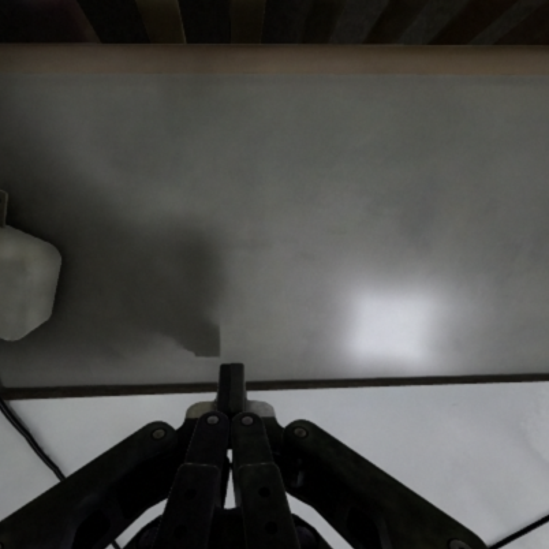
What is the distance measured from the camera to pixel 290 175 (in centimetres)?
13.9

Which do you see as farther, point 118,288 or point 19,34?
point 19,34

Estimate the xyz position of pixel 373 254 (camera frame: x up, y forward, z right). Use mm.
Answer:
(6, 154, 46)

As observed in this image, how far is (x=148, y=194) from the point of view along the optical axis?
0.131m

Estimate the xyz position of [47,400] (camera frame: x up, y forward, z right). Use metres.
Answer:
(-0.077, 0.140, -0.140)

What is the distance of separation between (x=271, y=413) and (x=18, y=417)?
166 millimetres

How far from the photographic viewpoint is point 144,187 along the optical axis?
130 mm

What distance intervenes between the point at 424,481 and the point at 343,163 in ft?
0.755

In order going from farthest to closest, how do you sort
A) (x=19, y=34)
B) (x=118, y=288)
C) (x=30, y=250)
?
(x=19, y=34)
(x=118, y=288)
(x=30, y=250)

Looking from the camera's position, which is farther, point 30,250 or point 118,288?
point 118,288

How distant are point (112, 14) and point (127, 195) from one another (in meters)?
0.864

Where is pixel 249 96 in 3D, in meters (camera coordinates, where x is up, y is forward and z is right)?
(0.067, 0.129, -0.014)

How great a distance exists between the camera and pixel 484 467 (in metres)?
0.206

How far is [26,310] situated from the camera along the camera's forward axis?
0.109m

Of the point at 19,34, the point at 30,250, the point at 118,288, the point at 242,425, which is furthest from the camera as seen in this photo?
the point at 19,34

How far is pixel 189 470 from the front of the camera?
0.067 meters

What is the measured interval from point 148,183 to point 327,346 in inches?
4.93

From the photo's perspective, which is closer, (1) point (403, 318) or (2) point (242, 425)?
(2) point (242, 425)

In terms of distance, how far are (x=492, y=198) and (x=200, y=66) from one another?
139mm

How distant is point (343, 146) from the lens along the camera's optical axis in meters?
0.140

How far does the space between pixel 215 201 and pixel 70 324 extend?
10.4cm

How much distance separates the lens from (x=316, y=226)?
14.6 cm

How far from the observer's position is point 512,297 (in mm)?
173
